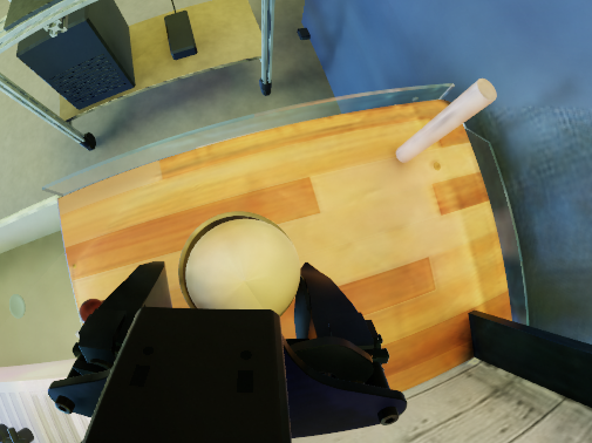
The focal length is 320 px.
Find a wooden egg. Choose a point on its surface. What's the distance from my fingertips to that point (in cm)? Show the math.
Where the fingertips would meet: at (231, 283), depth ≈ 13.1 cm
Wooden egg: at (239, 261), depth ≈ 9.4 cm
Forward = object depth - fingertip depth = 9.4 - 13.1 = -3.7 cm
Right of the fingertips ≈ 0.5 cm
Down from the fingertips ≈ -1.1 cm
Distance = √(forward² + right² + down²) = √((-3.7)² + 0.5² + (-1.1)²) = 3.9 cm
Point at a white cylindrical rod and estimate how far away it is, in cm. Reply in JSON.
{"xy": [469, 101], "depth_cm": 13.8}
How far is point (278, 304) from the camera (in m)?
0.100
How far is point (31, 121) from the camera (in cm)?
82.8
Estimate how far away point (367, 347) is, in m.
0.080
